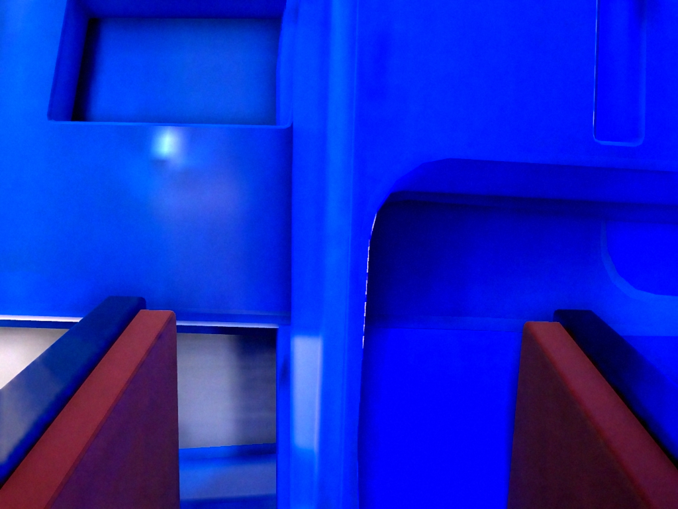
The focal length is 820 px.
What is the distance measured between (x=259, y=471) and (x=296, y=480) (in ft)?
0.11

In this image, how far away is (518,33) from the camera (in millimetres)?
71

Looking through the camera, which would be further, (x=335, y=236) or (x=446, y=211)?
(x=446, y=211)

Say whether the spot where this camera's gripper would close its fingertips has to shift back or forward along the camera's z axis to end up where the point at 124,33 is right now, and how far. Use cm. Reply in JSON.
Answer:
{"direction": "forward", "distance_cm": 2.5}

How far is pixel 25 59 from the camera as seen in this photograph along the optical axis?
0.297ft

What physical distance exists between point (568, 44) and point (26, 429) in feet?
0.17

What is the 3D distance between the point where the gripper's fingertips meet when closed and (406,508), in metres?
0.02

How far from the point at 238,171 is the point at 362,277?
2.7cm

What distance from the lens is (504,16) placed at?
2.79 inches

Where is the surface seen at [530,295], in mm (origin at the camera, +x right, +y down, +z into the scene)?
(21, 5, 91)

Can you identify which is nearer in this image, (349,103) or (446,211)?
(349,103)

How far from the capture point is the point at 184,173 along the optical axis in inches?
3.57

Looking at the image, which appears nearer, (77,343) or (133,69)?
(77,343)

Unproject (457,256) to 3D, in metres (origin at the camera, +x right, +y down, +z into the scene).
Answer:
(0.013, 0.000, 0.091)

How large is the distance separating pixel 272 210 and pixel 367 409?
0.081 ft

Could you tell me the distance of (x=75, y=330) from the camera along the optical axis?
6.4cm

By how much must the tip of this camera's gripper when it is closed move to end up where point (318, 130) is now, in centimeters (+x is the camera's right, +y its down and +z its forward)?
(-0.3, -2.8, 0.1)

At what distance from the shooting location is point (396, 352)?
0.09 metres

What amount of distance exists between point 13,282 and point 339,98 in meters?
0.04

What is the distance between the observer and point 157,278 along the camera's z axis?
9.0 centimetres

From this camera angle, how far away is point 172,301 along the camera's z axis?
0.09 metres

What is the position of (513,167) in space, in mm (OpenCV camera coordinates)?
(15, -8, 72)

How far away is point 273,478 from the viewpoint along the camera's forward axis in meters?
0.11

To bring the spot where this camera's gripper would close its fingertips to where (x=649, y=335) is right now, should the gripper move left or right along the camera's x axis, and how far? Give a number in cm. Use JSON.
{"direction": "right", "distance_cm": 3.4}

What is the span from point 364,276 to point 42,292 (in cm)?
4.0
